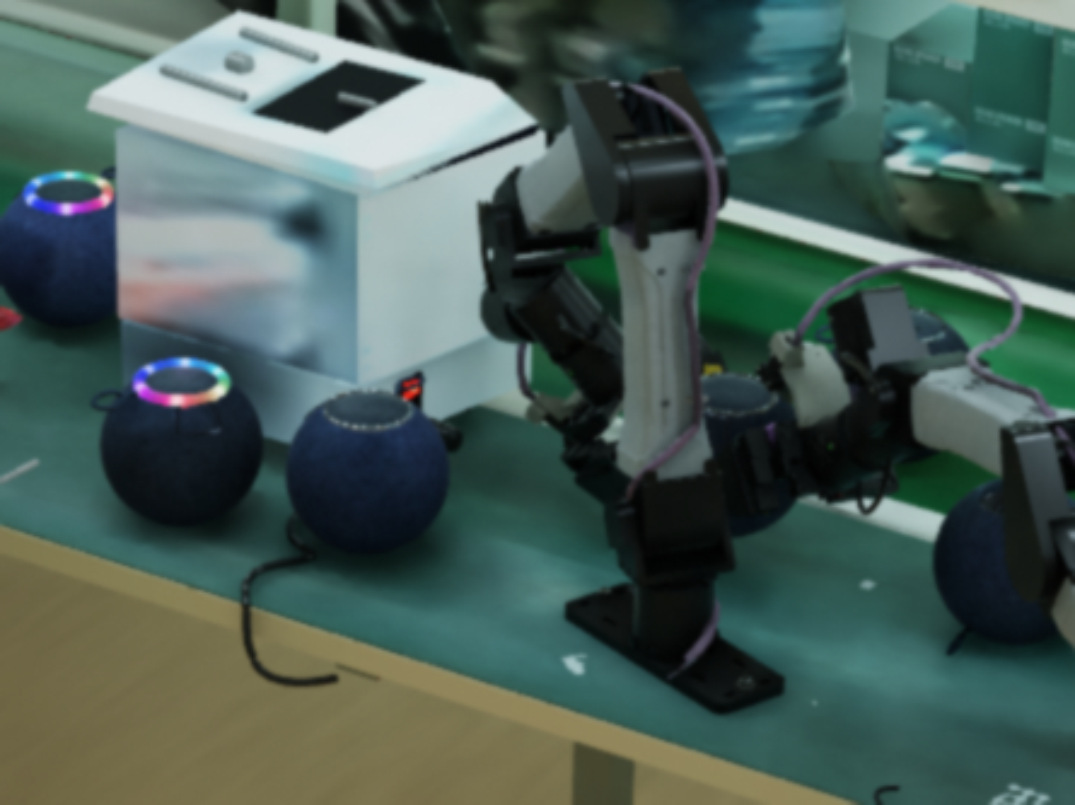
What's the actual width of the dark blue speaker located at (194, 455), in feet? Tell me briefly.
Close to 0.4 ft.
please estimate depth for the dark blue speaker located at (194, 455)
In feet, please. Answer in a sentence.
Its depth is about 13.7 ft.
